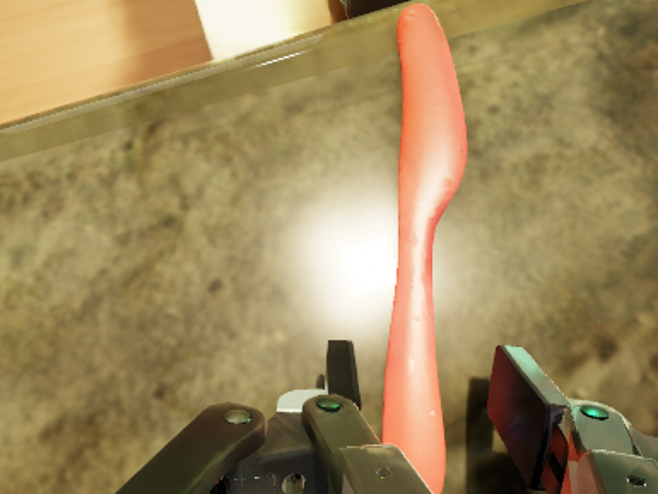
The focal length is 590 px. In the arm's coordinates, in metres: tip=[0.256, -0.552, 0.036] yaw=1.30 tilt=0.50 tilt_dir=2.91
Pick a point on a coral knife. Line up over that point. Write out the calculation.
Coral knife: at (421, 65)
Spot straight below the gripper: (410, 379)
Gap right in the picture ≈ 0.005 m
Gap up in the picture ≈ 0.107 m
Picture right, in the arm's axes = (cos(yaw), sin(yaw)) = (cos(1.30), sin(1.30)) = (0.267, 0.964)
Picture up, in the arm's axes = (-sin(yaw), cos(yaw)) = (-0.964, 0.267)
Move = gap right × picture right + gap up × picture up = 0.005 × (0.267, 0.964) + 0.107 × (-0.964, 0.267) = (-0.102, 0.033) m
New position = tip + move = (0.256, -0.552) + (-0.102, 0.033) = (0.154, -0.519) m
Distance to move = √((-0.102)² + 0.033²) = 0.107 m
Lined up before moving (within 0.02 m)? 0.107 ≥ 0.02, so no
